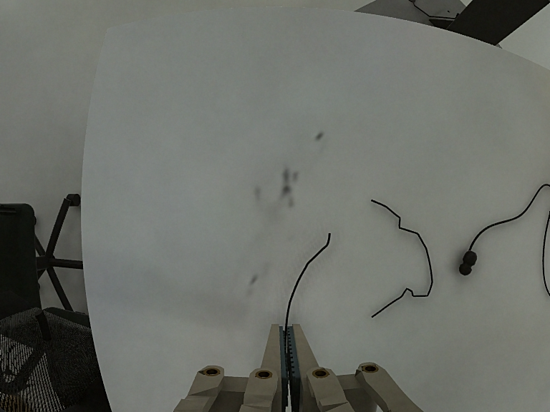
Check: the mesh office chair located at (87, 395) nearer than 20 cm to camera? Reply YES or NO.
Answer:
NO
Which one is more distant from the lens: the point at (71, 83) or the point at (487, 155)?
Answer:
the point at (71, 83)
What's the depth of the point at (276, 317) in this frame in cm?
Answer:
roughly 17.2 cm
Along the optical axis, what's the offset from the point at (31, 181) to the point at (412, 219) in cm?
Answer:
roughly -74.5 cm
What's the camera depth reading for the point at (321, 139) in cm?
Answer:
roughly 17.6 cm
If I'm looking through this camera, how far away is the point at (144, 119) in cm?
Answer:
roughly 17.6 cm
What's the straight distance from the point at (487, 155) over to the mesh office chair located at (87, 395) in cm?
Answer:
roughly 54.3 cm
